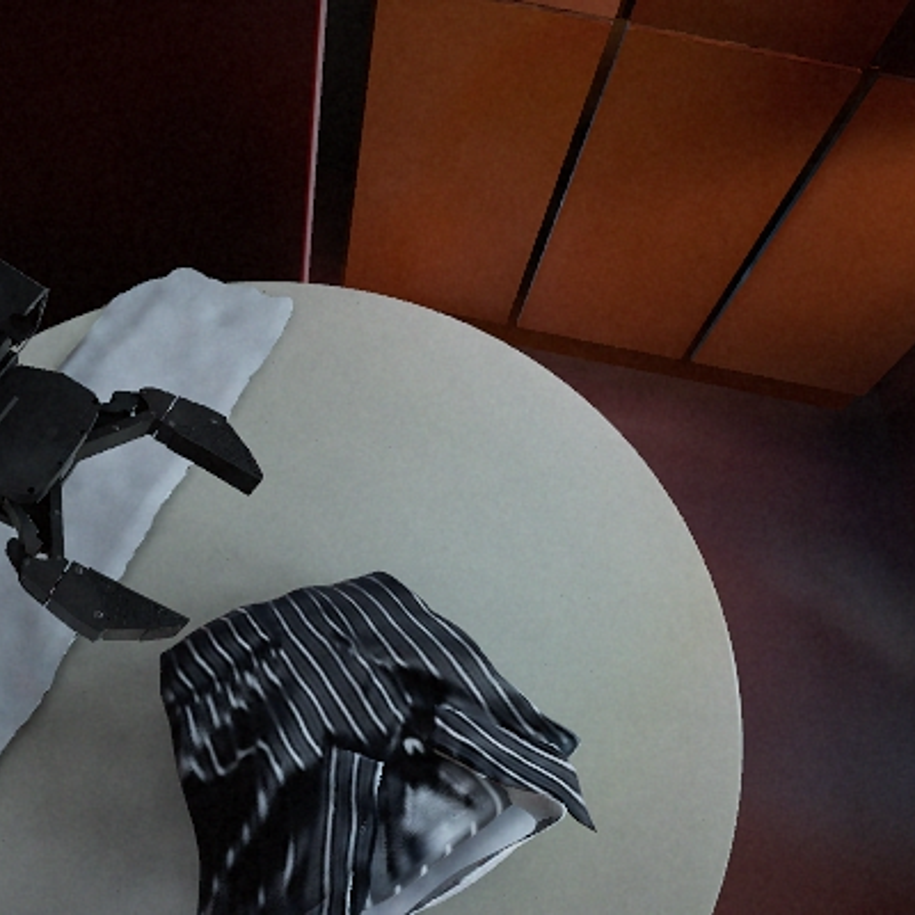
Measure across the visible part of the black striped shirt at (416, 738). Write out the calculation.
Actual size ≈ 24.7 cm
Edges: (178, 779), (548, 716)
Apparent size = √((548 - 178)² + (779 - 716)²) = 375 px
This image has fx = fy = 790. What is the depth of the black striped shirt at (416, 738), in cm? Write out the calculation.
Depth = focal length · actual size / apparent size = 790 · 24.7 / 375 = 52.0 cm
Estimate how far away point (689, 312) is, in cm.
168.5
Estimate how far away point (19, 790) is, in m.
0.575
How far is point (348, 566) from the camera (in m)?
0.708
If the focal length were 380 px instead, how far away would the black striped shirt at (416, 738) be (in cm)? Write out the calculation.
Depth = focal length · actual size / apparent size = 380 · 24.7 / 375 = 25.0 cm
